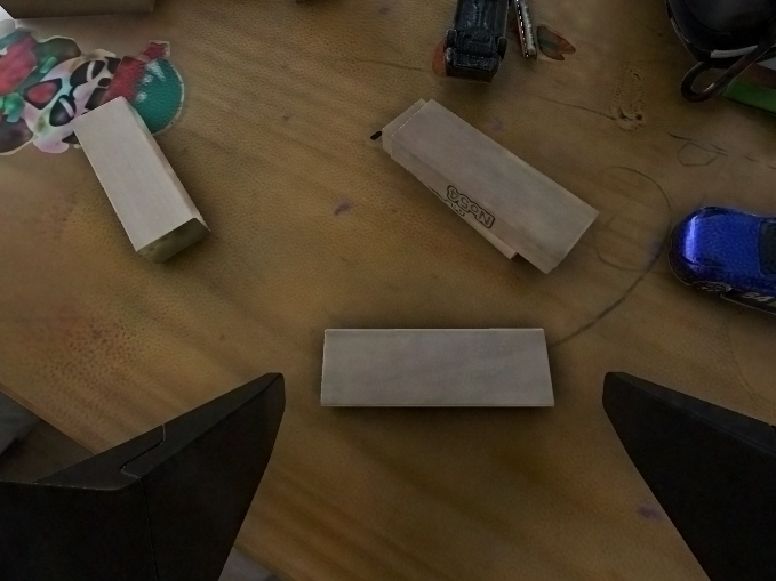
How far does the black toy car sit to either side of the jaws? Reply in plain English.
Looks like 2.4 cm to the right.
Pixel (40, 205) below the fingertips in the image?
No.
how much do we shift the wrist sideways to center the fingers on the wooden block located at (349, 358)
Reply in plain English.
I'd say 2.9 cm to the left.
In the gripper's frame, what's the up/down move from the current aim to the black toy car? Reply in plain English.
You need 11.5 cm up.
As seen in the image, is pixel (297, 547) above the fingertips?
No.
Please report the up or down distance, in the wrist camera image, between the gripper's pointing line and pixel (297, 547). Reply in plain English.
Looks like 5.8 cm down.
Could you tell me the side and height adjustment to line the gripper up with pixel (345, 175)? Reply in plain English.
3.6 cm to the left and 5.9 cm up.
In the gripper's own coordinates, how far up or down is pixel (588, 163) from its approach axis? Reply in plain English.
You'd move 6.4 cm up.
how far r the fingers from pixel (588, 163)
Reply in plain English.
The fingertips are 12.7 cm from pixel (588, 163).
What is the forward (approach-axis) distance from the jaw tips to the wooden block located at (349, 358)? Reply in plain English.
Close to 2.4 cm.
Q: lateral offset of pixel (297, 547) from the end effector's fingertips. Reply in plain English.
Best guess: 4.4 cm to the left.
